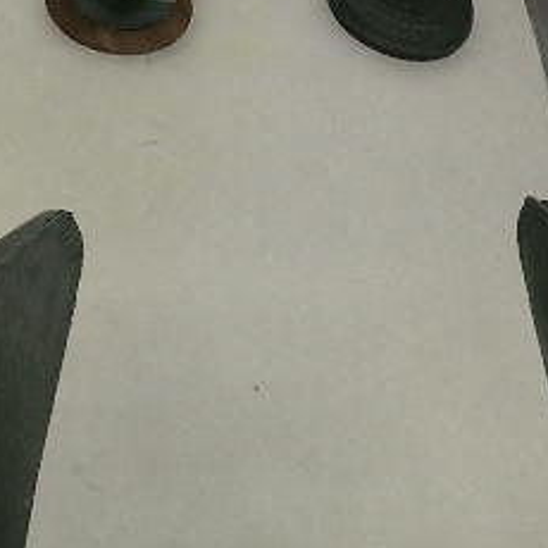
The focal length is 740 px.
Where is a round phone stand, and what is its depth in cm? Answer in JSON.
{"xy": [160, 22], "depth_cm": 47.7}
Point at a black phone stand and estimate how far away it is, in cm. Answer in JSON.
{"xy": [387, 15], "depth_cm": 51.9}
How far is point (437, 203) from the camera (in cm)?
46.0
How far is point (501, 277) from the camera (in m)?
0.44
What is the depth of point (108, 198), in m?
0.41
